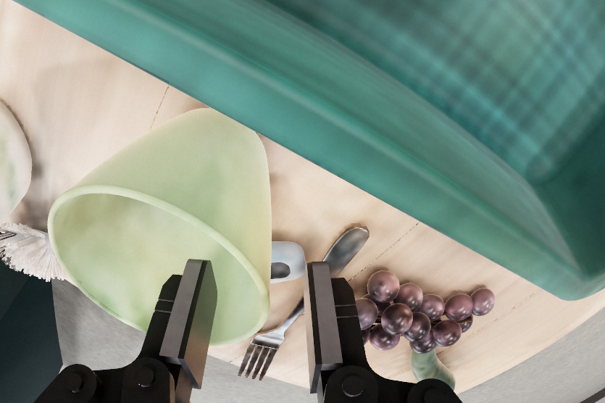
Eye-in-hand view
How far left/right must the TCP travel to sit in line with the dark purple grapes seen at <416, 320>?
Looks like 9.2 cm right.
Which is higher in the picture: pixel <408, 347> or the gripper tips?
The gripper tips are higher in the picture.
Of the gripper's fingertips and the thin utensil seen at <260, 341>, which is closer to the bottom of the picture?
The thin utensil seen at <260, 341> is closer to the bottom edge than the gripper's fingertips.
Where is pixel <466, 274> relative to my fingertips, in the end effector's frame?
Move 13.2 cm right, 7.9 cm down and 6.4 cm forward.
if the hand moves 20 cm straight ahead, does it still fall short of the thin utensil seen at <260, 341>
no
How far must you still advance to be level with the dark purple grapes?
4.1 cm more.
